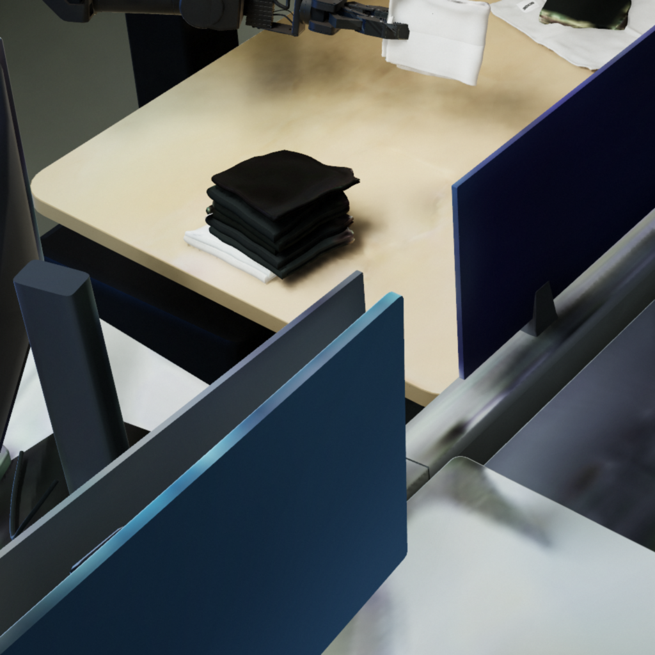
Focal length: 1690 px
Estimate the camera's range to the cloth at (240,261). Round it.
8 feet
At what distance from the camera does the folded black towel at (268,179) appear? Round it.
8 feet
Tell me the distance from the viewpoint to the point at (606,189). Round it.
8 feet
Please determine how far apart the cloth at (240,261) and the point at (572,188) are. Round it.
2 feet
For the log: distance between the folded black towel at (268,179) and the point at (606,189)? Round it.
2 feet
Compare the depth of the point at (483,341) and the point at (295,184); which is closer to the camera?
the point at (483,341)
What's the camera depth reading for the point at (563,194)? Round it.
7 feet
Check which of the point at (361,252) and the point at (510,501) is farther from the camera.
the point at (361,252)
